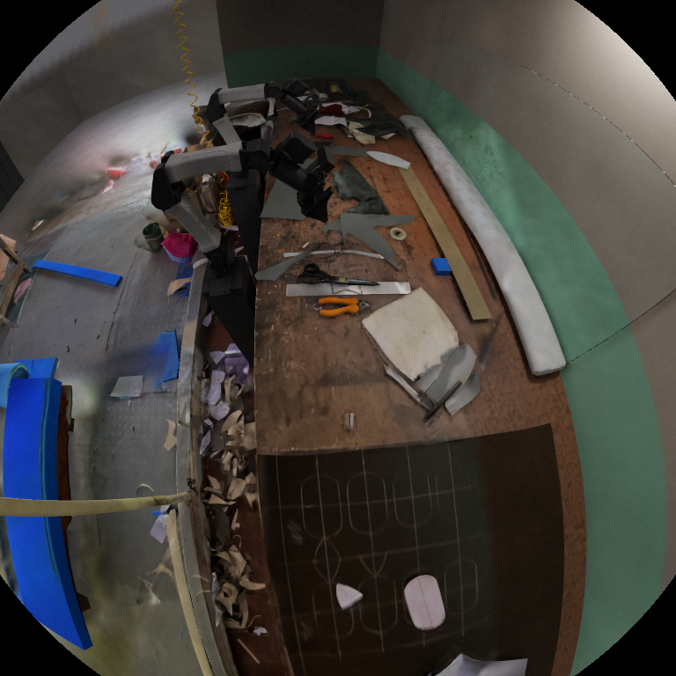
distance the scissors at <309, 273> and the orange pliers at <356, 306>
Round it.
20 centimeters.
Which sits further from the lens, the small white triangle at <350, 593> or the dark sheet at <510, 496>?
The dark sheet.
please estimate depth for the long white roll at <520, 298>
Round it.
83 centimeters.
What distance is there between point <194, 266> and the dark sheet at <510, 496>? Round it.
211 centimeters.
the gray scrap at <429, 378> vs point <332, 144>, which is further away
Point <332, 144>.
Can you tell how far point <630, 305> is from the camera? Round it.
47 centimeters.
